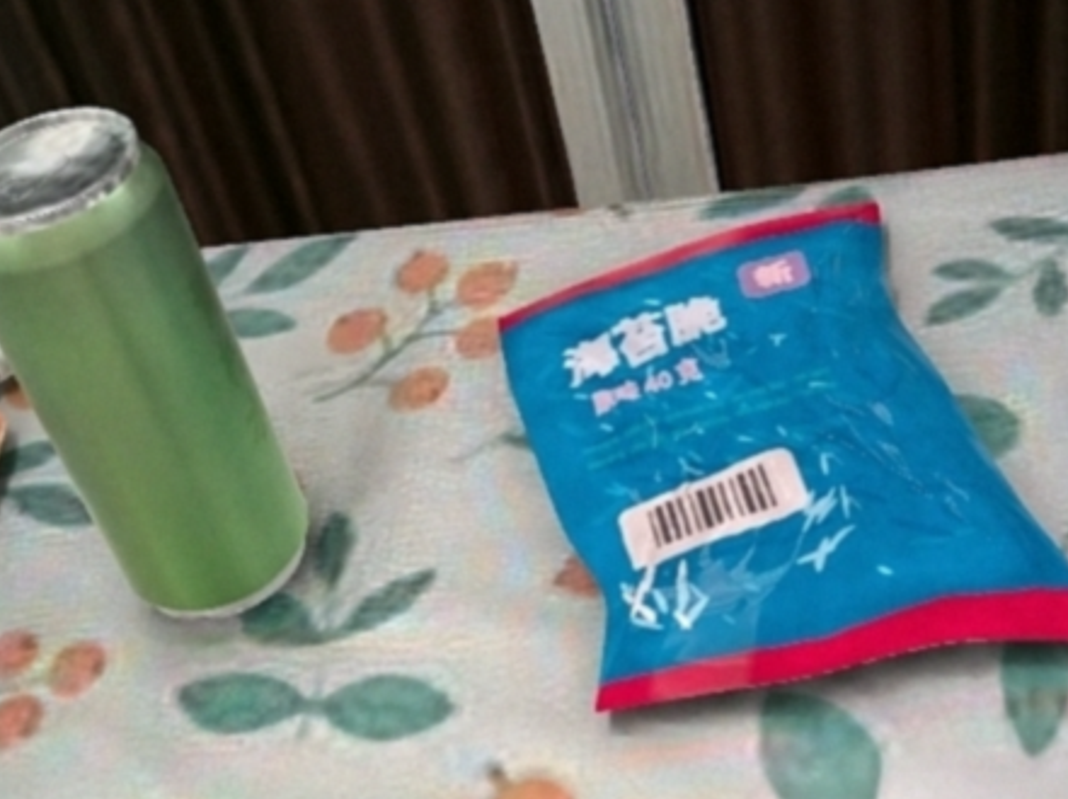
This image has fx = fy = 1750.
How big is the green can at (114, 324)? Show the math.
True span ≈ 14.0 cm
Edges: (14, 124), (254, 604)
Span in the image = sqrt((254 - 14)^2 + (604 - 124)^2) = 537 px
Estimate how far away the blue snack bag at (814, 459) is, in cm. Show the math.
True span ≈ 11.0 cm
Edges: (562, 527), (968, 419)
Span in the image = sqrt((968 - 562)^2 + (527 - 419)^2) = 420 px
Distance from the camera = focal length * true span / span in the image = 1750 * 11.0 / 420 = 45.8 cm
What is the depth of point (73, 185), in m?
0.407
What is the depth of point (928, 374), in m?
0.471
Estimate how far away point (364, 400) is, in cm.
54.5
